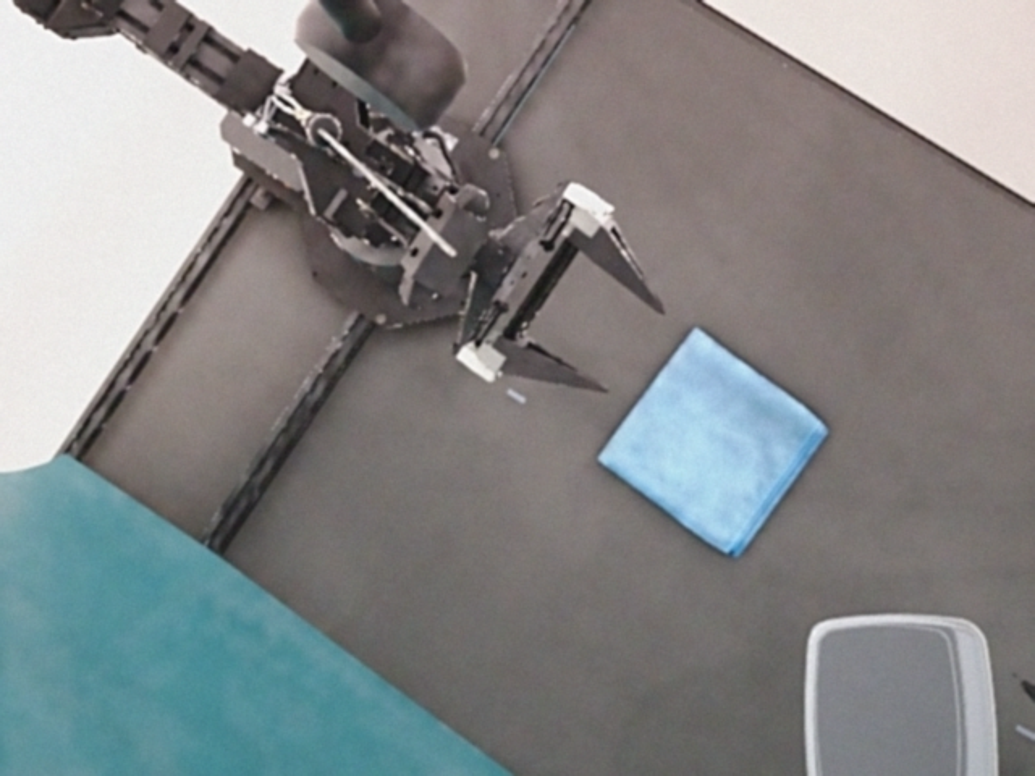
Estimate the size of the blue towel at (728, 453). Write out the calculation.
Real span ~ 15.7 cm
Opposite edges: (645, 392), (782, 494)
Span in pixels = sqrt((782 - 645)**2 + (494 - 392)**2) = 171 px
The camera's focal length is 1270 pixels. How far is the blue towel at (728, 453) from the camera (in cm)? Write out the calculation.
Depth = focal length * real span / span in pixels = 1270 * 15.7 / 171 = 116.6 cm
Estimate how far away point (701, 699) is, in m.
1.177
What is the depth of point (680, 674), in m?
1.181
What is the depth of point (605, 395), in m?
1.208
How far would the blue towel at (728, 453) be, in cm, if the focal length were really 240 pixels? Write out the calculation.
Depth = focal length * real span / span in pixels = 240 * 15.7 / 171 = 22.0 cm
